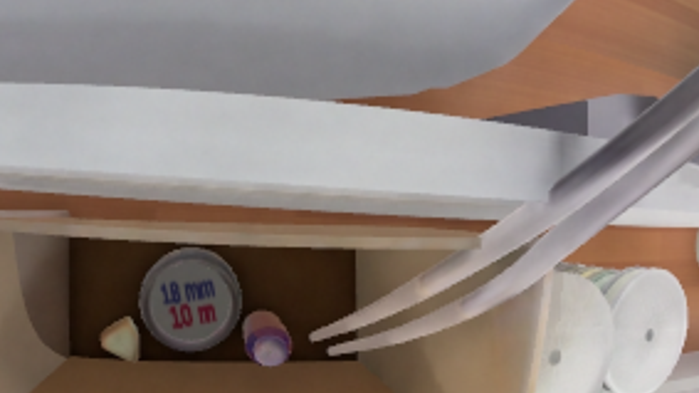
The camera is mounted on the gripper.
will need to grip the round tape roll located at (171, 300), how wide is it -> 6.1 cm.
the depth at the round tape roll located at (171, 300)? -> 27.1 cm.
